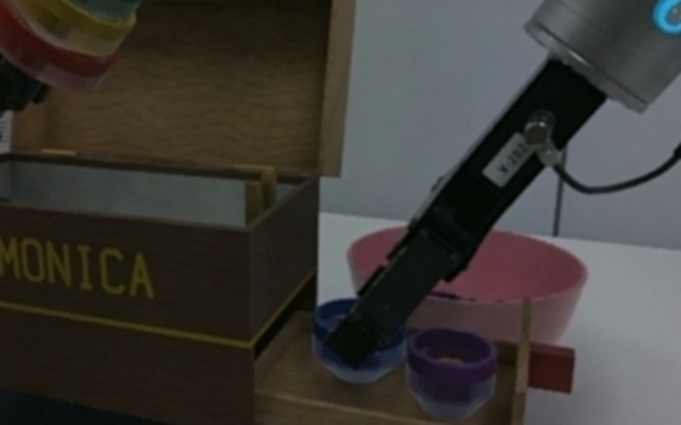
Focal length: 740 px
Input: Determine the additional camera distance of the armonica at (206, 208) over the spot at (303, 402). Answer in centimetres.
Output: 9.0 cm
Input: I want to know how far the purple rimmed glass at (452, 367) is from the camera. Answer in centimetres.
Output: 31.2 cm
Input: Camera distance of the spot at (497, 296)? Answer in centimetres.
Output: 54.8 cm
